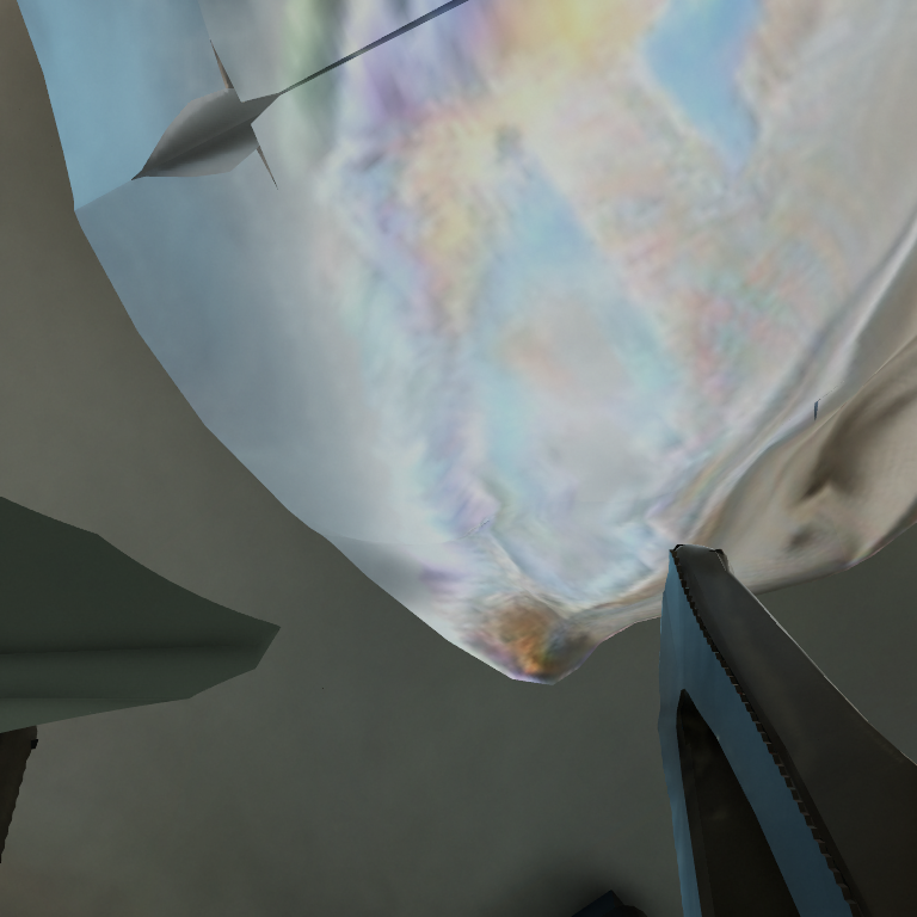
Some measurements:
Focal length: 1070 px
Seen from the wrist camera, the surface at [638, 832] is offset from the fingertips by 0.091 m to the right.
With respect to the gripper tips, the lateral displacement of the surface at [217, 24] is 0.028 m to the left.
The left/right gap between the gripper fingers and the surface at [238, 67] measures 0.025 m to the left.
Ignoring sideways offset, the surface at [238, 67] is ahead of the fingertips along the gripper's axis by 0.102 m.
The image puts the surface at [217, 24] at a depth of 0.177 m.
